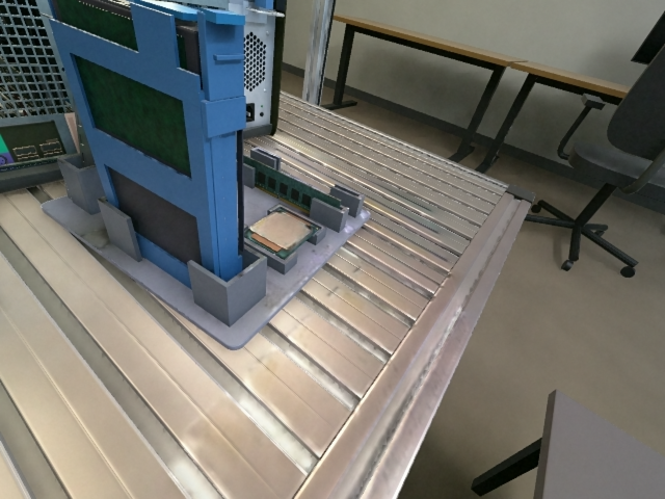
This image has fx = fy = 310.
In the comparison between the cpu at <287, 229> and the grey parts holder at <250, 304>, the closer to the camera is the grey parts holder.
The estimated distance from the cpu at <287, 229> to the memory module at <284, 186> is 6.6 cm.
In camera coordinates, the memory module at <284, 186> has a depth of 31.2 cm.
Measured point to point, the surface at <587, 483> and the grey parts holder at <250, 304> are 58.5 cm apart.
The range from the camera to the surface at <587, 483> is 45.3 cm.
